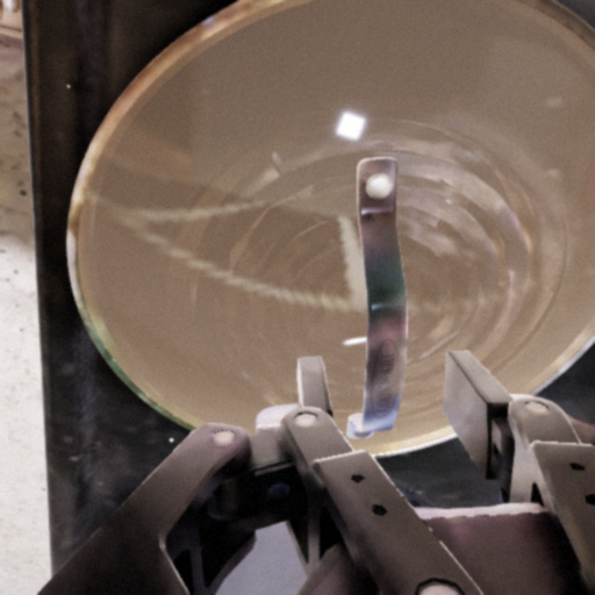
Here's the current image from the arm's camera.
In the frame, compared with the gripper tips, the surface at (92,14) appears higher.
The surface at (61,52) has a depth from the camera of 0.168 m.
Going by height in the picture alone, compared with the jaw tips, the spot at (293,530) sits lower.
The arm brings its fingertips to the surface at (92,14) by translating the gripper 0.089 m to the left, 0.112 m up and 0.034 m forward.
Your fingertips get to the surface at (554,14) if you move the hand 0.056 m to the right, 0.112 m up and 0.026 m forward.
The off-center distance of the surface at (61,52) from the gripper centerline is 0.099 m to the left.
